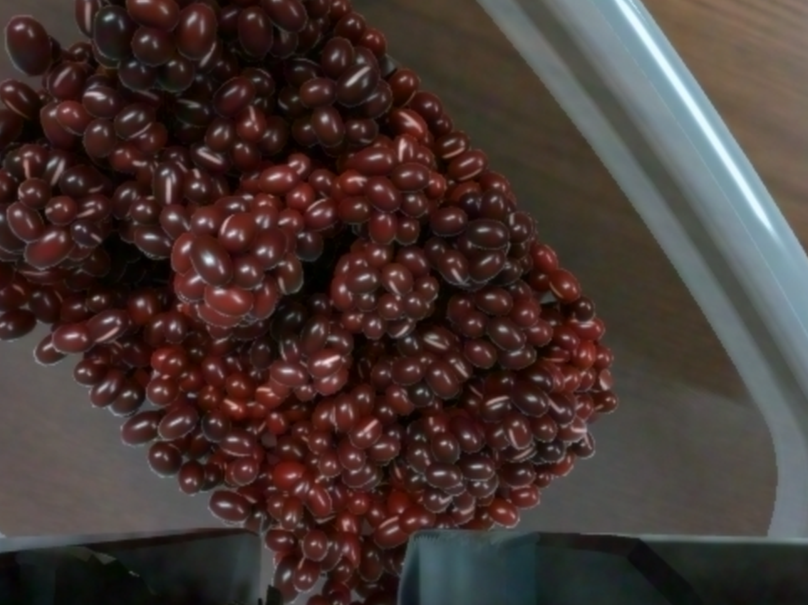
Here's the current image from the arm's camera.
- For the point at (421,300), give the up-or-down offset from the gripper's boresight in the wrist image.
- 1.6 inches up in the wrist view.
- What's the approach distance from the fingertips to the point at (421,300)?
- Looks like 0.7 inches.
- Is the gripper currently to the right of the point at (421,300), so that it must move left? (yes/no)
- No
